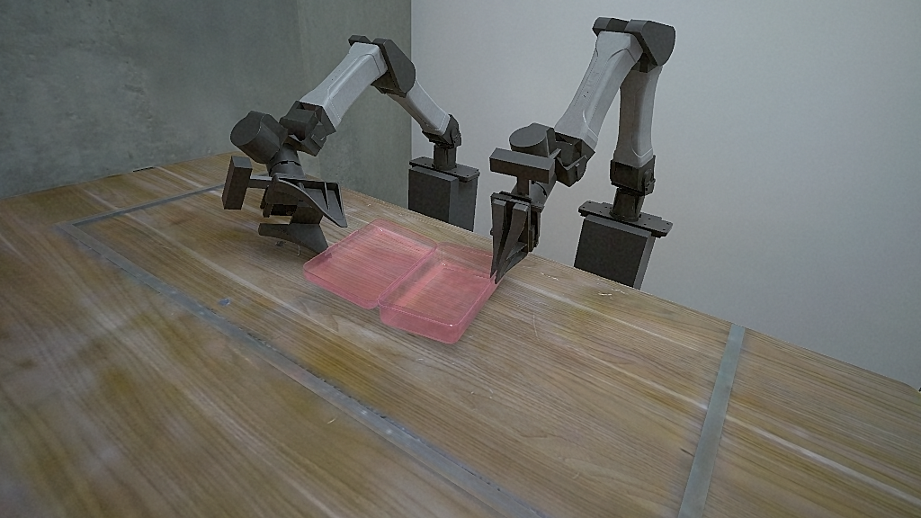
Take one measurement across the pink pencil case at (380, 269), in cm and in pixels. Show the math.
Real size ~ 26.1 cm
Edges: (322, 252), (485, 302)
Size in pixels = sqrt((485 - 322)**2 + (302 - 252)**2) = 170 px
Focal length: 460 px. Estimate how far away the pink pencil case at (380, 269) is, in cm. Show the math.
Distance from the camera = focal length * real size / size in pixels = 460 * 26.1 / 170 = 70.6 cm
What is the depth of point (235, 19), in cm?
117.7
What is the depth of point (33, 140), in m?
0.920
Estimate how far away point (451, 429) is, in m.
0.482
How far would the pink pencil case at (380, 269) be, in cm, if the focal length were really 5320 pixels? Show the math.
Distance from the camera = focal length * real size / size in pixels = 5320 * 26.1 / 170 = 816.8 cm
